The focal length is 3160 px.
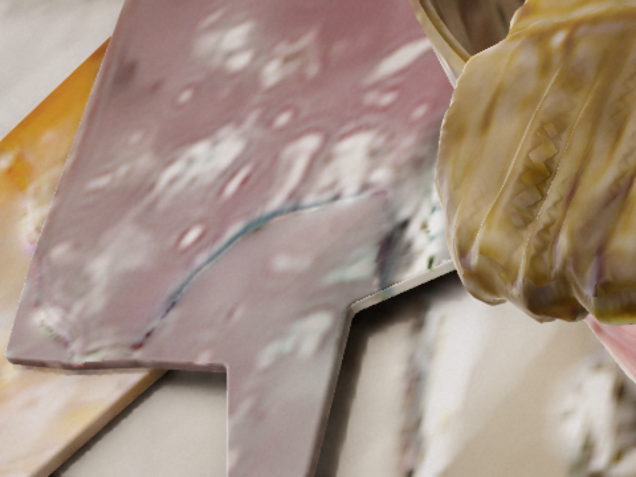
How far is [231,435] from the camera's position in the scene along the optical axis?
1.610ft

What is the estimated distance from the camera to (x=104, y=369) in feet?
1.722

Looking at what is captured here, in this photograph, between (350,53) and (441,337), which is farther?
(350,53)

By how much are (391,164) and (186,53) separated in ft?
0.237

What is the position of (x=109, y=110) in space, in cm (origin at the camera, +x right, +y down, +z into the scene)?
(-3.8, -2.3, 58.0)

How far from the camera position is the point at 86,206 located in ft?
1.838

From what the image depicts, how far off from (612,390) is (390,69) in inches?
3.87

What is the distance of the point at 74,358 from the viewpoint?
0.528 meters

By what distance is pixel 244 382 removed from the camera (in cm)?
49.9

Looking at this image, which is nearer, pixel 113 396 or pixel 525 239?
pixel 525 239

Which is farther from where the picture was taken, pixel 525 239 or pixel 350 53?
pixel 350 53

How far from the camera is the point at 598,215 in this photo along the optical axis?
1.164 feet

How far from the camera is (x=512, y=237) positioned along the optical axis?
36.1 cm

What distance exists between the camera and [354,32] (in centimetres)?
55.7

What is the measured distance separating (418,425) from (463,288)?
1.16 inches

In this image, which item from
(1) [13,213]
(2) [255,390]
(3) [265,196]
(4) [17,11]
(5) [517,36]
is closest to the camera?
(5) [517,36]

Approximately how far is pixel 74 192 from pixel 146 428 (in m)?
0.065

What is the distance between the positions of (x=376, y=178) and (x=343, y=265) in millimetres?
20

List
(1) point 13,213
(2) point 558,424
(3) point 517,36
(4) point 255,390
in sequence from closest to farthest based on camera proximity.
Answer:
(3) point 517,36 < (2) point 558,424 < (4) point 255,390 < (1) point 13,213

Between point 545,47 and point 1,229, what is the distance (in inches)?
8.33

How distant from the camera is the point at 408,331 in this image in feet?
1.641

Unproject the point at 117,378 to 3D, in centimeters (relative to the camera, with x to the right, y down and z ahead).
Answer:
(-3.3, 2.3, 52.2)

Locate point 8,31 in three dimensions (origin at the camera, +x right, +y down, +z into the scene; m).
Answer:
(-0.062, -0.042, 0.636)
